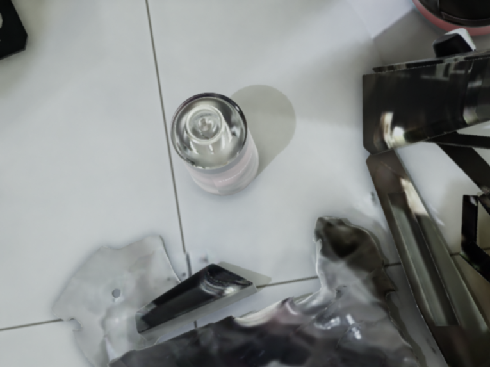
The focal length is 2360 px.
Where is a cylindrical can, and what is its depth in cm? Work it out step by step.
Position in the image: (216, 166)
Opposite edges: (184, 163), (247, 124)
Size in pixels = √((247 − 184)² + (163 − 124)²) = 74 px
Physical size ≈ 6.9 cm
Distance = focal length × physical size ÷ size in pixels = 2360 × 6.9 ÷ 74 = 220.1 cm
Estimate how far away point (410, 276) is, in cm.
229.3
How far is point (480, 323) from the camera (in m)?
2.279
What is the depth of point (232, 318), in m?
2.235
